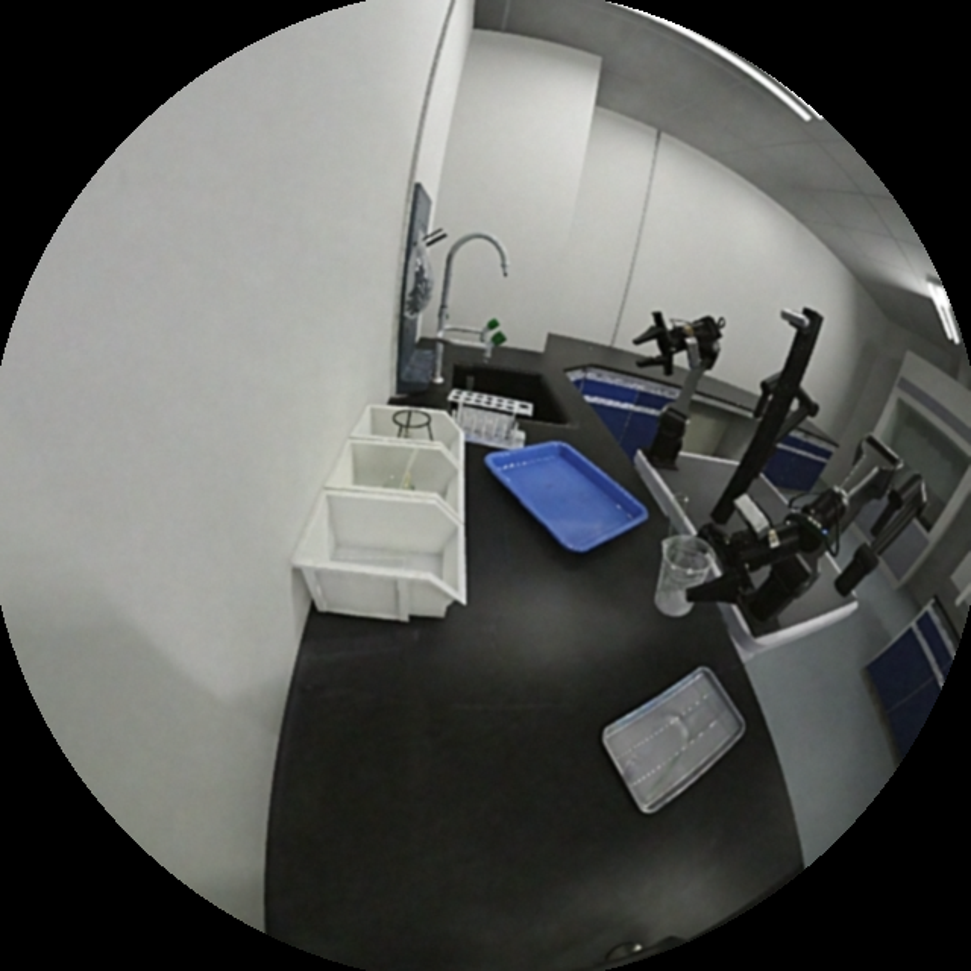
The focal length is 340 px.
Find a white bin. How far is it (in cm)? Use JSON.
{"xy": [436, 478], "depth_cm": 69.9}
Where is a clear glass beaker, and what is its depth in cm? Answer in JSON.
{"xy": [692, 563], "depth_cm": 44.3}
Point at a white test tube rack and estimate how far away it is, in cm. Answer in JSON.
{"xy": [468, 416], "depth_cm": 95.6}
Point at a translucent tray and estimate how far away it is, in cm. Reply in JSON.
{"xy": [688, 742], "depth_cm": 35.0}
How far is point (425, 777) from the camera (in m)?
0.304
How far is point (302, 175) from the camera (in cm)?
22.2
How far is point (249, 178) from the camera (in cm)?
15.1
